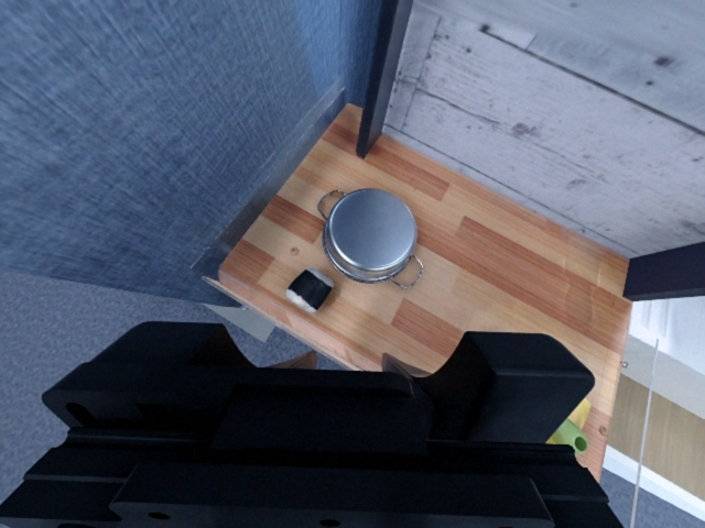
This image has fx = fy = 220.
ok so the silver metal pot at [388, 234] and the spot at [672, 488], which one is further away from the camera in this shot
spot at [672, 488]
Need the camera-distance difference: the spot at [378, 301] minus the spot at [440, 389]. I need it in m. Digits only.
0.158
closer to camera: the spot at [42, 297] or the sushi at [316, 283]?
sushi at [316, 283]
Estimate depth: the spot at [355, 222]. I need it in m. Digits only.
0.209
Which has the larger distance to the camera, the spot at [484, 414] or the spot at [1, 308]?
spot at [1, 308]
